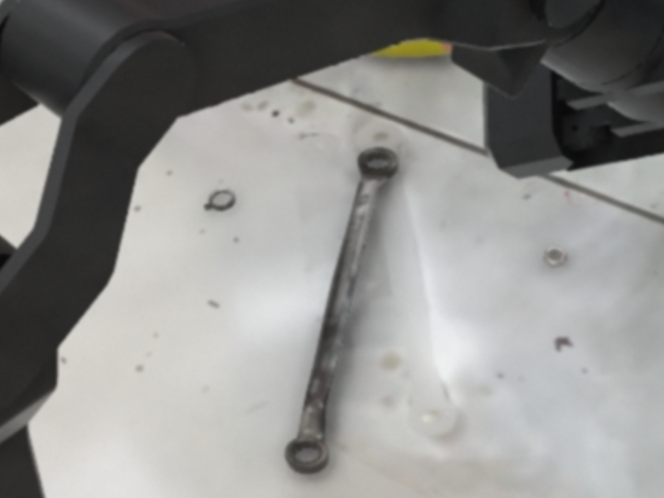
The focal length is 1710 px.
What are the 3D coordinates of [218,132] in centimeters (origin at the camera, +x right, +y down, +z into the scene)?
(-6.8, -7.0, 102.1)

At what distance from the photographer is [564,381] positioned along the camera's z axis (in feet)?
2.886

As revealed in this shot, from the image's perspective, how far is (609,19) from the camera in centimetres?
64.6

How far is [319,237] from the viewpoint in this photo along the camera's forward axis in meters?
0.961

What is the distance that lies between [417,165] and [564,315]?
0.449 feet

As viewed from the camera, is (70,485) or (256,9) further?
(70,485)

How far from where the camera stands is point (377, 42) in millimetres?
557

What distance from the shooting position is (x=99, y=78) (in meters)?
0.466

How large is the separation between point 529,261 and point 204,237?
0.185 meters

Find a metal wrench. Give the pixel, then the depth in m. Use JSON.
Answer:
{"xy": [358, 215], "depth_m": 0.943}

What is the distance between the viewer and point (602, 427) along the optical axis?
33.84 inches

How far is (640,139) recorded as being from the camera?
79.5 cm

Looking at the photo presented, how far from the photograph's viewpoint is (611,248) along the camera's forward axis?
0.928m

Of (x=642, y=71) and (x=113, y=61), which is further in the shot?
(x=642, y=71)

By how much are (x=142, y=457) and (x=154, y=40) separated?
450mm

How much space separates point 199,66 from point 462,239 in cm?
46.4

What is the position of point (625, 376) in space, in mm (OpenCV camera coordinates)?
(150, 65, 877)

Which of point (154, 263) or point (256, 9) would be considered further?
point (154, 263)
